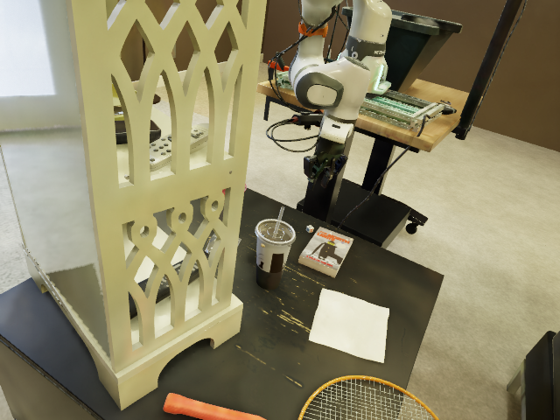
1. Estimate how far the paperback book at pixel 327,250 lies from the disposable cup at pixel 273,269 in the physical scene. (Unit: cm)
Roughly 22.8 cm.
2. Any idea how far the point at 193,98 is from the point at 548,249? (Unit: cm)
Roughly 225.7 cm.
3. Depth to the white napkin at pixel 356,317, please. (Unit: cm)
Roughly 92.2 cm.
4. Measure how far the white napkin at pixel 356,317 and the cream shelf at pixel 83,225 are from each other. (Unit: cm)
Roughly 64.0 cm.
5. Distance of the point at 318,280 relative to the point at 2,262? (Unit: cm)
Roughly 116.4 cm.
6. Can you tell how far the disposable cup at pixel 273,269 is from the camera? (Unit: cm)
Roughly 90.9 cm.
